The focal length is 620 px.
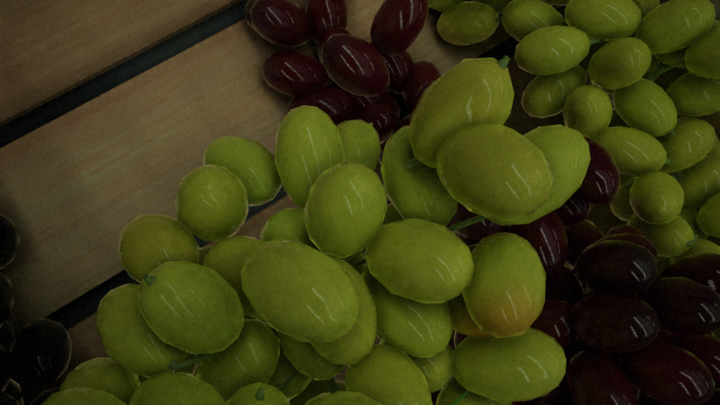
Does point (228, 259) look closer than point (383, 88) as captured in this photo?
Yes

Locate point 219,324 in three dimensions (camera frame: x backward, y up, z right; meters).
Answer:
(-0.137, -0.027, -0.031)

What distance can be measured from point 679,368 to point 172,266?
153 millimetres

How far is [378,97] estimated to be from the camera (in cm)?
26.1

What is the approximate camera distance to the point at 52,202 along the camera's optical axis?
0.804 feet

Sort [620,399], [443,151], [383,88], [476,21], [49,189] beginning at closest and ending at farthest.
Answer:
[443,151] < [620,399] < [383,88] < [49,189] < [476,21]

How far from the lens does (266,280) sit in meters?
0.125

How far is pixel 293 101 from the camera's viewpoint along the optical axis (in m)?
0.258

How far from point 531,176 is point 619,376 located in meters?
0.109

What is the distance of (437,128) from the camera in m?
0.133

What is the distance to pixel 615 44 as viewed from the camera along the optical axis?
0.233 m

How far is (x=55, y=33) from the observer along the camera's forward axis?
0.802ft

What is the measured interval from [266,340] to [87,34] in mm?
161

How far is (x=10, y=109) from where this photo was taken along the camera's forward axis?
0.790 ft

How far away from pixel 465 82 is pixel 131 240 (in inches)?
3.58

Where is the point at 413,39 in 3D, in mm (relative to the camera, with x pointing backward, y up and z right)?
(-228, 60, 20)

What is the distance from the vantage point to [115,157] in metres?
0.251

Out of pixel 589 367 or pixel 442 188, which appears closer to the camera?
pixel 442 188

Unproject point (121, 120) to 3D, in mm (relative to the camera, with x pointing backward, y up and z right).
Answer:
(-251, 33, -97)

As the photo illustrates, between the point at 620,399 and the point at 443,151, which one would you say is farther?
the point at 620,399

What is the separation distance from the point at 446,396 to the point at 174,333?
0.076 metres

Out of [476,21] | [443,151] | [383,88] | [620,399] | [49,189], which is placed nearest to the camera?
[443,151]

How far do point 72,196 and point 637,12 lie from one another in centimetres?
23.1
